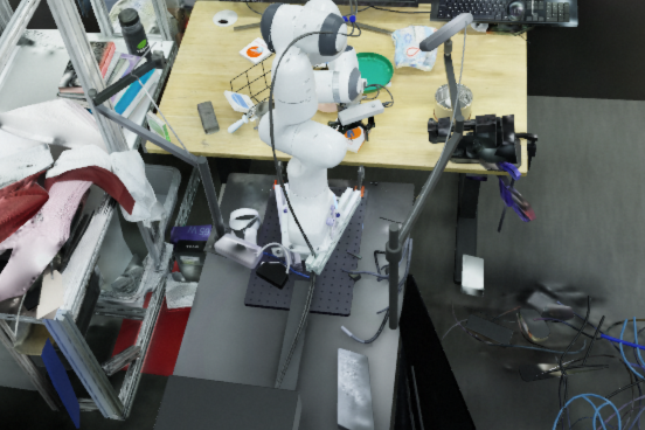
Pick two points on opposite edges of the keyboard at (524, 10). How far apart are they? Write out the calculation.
Actual size ≈ 47.7 cm
Endpoints: (431, 7), (576, 12)
Size in pixels = sqrt((576 - 431)^2 + (12 - 7)^2) = 145 px
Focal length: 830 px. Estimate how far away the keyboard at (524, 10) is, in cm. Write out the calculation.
Depth = focal length * actual size / size in pixels = 830 * 47.7 / 145 = 273.0 cm
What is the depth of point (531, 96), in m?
3.674
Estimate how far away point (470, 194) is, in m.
3.170
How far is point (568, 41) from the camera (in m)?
3.847
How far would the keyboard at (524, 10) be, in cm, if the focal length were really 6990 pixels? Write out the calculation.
Depth = focal length * actual size / size in pixels = 6990 * 47.7 / 145 = 2299.5 cm
